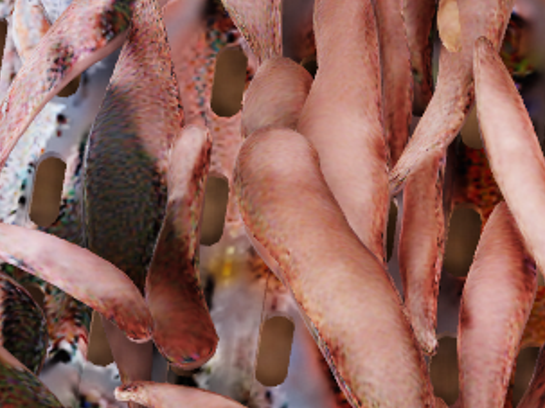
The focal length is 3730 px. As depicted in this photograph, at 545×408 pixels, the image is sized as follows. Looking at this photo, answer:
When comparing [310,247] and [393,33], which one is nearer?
[310,247]

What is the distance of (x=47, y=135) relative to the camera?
1.053 metres

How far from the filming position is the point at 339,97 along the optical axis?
99.1 cm

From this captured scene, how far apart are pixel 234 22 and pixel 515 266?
128 millimetres

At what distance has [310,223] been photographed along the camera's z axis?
94.9cm

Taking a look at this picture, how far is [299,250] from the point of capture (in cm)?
94.5

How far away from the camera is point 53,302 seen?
1.029 meters

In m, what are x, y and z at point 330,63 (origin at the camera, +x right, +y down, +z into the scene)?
(0.015, -0.038, 1.001)

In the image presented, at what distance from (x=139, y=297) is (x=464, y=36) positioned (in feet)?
0.374

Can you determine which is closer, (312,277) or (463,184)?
(312,277)

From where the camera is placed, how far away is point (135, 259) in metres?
1.002

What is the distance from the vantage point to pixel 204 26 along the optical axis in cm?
106.6

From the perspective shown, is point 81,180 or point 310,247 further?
point 81,180

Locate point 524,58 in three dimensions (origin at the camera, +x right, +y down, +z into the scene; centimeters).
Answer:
(7.2, -4.1, 106.0)

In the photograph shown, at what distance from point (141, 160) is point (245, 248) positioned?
44mm

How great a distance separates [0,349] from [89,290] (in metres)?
0.030

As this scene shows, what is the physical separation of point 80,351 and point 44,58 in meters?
0.082

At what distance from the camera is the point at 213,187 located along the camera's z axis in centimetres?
105.7

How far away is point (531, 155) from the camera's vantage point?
969 millimetres

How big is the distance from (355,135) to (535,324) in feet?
0.268

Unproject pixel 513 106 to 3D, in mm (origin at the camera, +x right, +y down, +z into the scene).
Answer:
(63, -25, 976)
